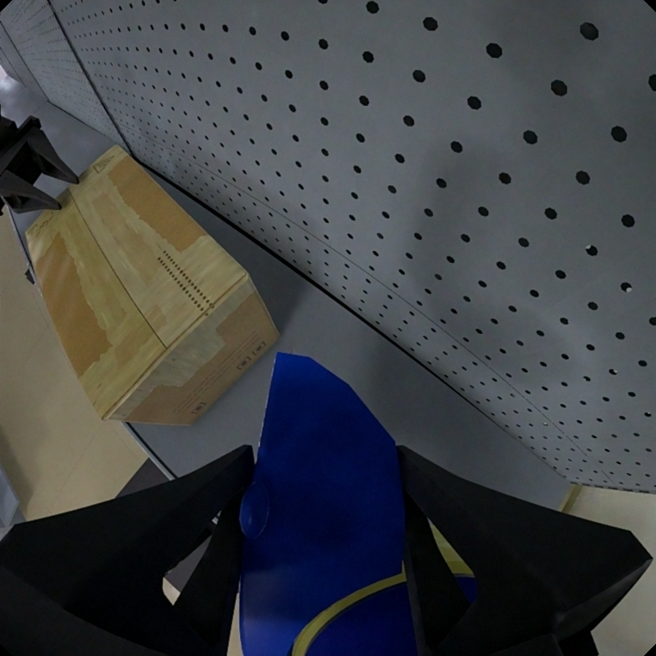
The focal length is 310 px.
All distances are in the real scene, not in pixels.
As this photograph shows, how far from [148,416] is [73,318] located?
100 mm

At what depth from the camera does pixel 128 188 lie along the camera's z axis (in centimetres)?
22.6

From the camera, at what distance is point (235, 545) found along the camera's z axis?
0.223 ft

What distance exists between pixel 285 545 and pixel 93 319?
8.35 inches

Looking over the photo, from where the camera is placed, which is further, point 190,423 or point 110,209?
point 190,423

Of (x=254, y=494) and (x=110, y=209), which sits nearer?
(x=254, y=494)

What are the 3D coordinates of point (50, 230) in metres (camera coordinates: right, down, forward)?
(-0.279, -0.098, 0.217)

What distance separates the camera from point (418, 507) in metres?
0.077

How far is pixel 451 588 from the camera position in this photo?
5.7 cm

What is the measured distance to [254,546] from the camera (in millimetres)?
71

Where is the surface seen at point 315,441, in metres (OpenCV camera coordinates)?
(-0.003, 0.031, 0.081)

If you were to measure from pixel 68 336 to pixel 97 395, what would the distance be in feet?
0.193

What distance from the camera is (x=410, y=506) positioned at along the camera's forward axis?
0.078 m

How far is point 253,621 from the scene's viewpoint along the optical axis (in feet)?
0.206

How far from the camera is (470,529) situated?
1.57 inches

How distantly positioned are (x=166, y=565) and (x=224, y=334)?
20.7 cm

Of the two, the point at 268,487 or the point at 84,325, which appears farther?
the point at 84,325

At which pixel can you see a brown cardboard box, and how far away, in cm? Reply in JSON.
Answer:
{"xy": [143, 265], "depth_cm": 20.2}
